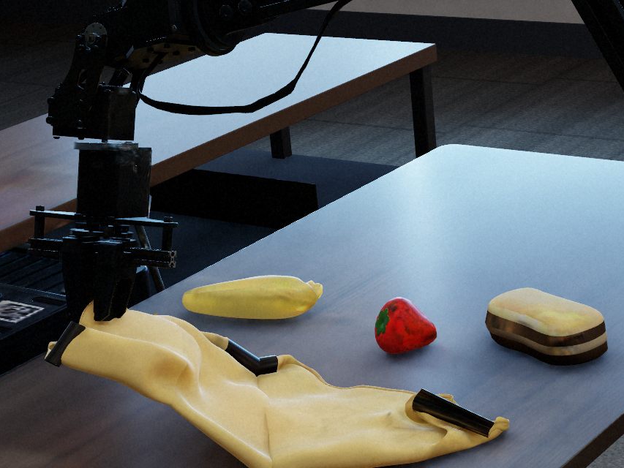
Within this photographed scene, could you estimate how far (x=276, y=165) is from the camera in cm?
177.8

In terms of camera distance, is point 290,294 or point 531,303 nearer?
point 531,303

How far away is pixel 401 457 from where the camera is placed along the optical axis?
40.44 inches

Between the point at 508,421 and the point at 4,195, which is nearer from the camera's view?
the point at 508,421

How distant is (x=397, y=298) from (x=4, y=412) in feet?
0.922

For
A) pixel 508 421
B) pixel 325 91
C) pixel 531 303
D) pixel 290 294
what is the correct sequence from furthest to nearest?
pixel 325 91, pixel 290 294, pixel 531 303, pixel 508 421

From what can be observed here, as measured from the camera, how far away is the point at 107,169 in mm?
1046

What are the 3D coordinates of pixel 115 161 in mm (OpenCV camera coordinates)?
(-120, -44, 1044)

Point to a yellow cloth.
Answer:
(248, 420)

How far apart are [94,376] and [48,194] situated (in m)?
0.160

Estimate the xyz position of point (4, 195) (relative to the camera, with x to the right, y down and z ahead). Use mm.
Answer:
(-234, -29, 1309)

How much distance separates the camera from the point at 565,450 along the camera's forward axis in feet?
3.413

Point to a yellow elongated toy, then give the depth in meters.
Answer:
(287,301), 1.270 meters

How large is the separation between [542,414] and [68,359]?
304 millimetres

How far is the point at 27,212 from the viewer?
126.2 cm

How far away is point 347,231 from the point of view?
1465 mm

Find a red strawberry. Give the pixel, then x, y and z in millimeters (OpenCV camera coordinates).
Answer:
(412, 327), at (70, 65, 1185)

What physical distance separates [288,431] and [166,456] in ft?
0.271

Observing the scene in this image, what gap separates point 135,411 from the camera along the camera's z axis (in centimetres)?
115.5

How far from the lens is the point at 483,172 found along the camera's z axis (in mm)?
1588
